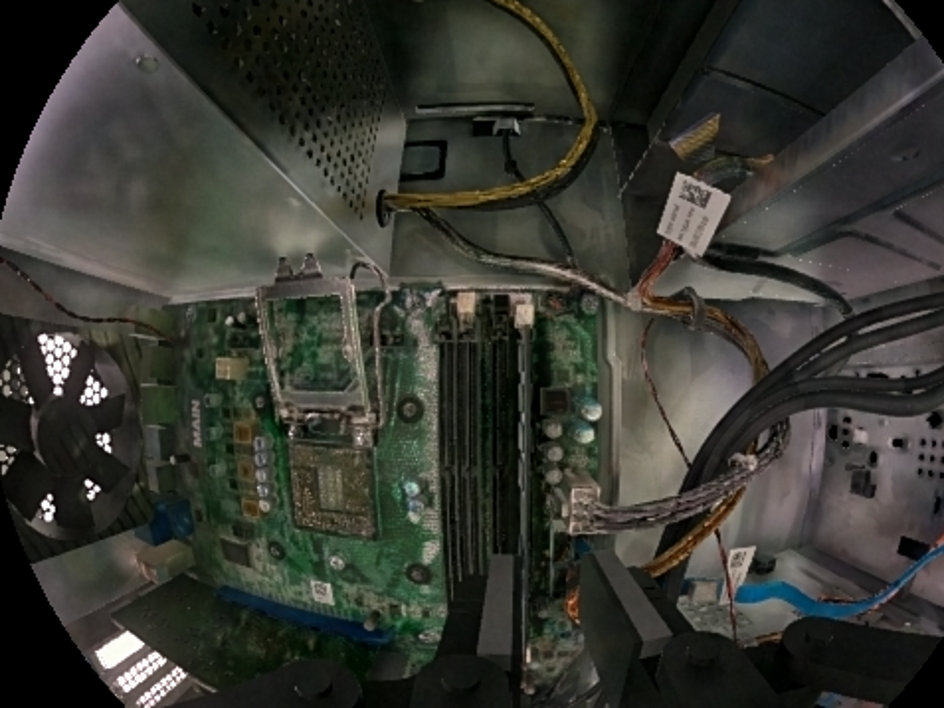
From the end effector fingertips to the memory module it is 4.0 centimeters.
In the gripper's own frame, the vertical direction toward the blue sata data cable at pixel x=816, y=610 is down.
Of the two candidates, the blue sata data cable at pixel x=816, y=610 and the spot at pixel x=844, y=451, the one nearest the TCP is the blue sata data cable at pixel x=816, y=610.
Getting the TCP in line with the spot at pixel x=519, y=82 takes 0.5 centimeters left and 18.8 centimeters up.
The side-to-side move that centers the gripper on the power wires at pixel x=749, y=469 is 6.1 centimeters right.
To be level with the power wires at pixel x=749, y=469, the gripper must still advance 1.6 centimeters.
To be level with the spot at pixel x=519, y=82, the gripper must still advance 5.5 centimeters.
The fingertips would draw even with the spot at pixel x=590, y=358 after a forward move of 7.2 centimeters.
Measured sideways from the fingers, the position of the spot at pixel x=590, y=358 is 2.4 centimeters right.
